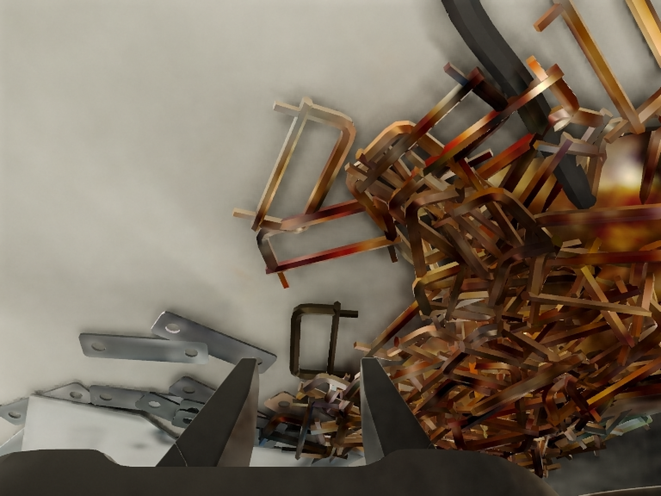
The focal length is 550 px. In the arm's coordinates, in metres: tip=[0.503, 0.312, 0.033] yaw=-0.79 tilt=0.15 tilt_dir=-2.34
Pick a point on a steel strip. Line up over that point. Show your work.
Steel strip: at (239, 348)
Where the gripper would land: (310, 330)
Offset right in the picture ≈ -0.021 m
Offset up in the picture ≈ -0.006 m
Picture right, in the arm's axes = (cos(yaw), sin(yaw)) = (cos(-0.79), sin(-0.79)) = (0.704, -0.710)
Picture up, in the arm's axes = (-sin(yaw), cos(yaw)) = (0.710, 0.704)
Move = offset right · picture right + offset up · picture up = -0.021 · (0.704, -0.710) + (-0.006) · (0.710, 0.704) = (-0.019, 0.011) m
Target = tip + move = (0.503, 0.312) + (-0.019, 0.011) = (0.484, 0.323) m
Length of the move = √((-0.019)² + 0.011²) = 0.022 m
Already lined up (within 0.02 m)? 0.022 ≥ 0.02, so no
